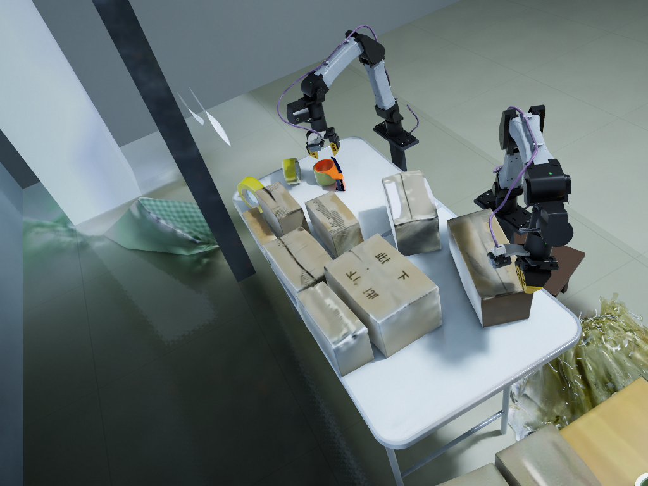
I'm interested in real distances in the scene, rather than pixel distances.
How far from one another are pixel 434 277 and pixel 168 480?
1347 mm

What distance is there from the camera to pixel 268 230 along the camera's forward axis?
1.643 meters

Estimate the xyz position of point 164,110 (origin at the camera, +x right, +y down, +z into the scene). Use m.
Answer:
(-0.627, -0.522, 1.951)

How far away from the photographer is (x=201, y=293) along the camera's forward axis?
2638 mm

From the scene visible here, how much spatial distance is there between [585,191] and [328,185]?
59.22 inches

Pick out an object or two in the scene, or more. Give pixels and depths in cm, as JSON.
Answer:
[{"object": "large brown box", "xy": [363, 274], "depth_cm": 129.9}, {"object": "green checked cloth", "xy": [142, 231], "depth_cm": 281.9}, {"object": "cardboard box", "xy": [406, 218], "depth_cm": 143.6}]

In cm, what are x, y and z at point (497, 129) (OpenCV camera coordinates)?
(108.4, -70.9, 309.2)

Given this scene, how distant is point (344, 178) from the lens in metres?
1.870

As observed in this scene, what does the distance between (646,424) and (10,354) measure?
267.5 centimetres

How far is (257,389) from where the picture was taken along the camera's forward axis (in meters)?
2.149

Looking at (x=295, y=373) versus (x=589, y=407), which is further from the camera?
(x=295, y=373)

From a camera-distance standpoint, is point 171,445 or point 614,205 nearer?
point 171,445

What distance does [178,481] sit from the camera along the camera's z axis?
1935mm

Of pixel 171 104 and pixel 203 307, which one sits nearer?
pixel 171 104

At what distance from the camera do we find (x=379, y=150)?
3.208m

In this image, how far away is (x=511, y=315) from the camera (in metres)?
1.260

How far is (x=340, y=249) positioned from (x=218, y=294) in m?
1.265

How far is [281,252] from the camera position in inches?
58.92
